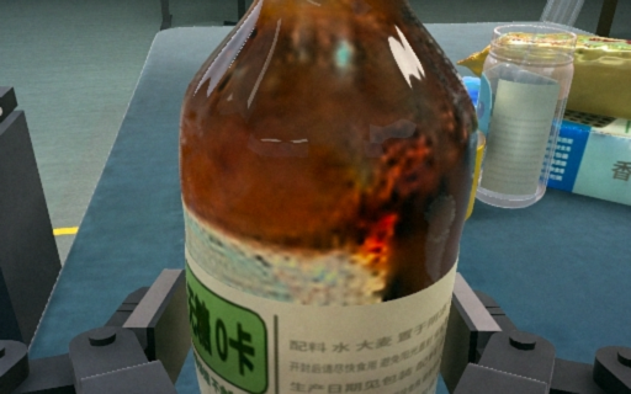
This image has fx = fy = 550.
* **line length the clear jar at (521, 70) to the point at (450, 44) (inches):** 21.0
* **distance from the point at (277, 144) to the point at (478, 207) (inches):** 12.5
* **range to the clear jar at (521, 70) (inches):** 13.2
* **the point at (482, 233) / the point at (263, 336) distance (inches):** 10.7
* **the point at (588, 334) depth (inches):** 10.7
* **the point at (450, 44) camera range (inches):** 33.0
